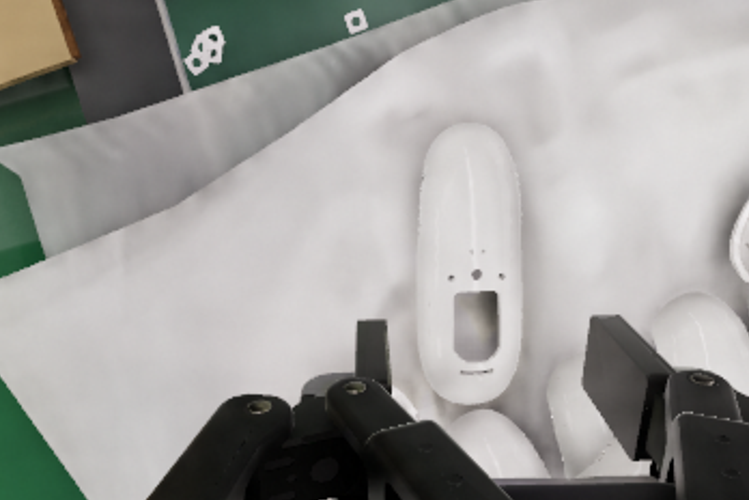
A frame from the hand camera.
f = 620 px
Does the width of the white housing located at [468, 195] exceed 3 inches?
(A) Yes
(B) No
B
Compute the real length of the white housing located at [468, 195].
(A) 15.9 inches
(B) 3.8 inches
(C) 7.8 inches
B
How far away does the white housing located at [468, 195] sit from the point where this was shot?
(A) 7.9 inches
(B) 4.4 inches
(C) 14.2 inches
A
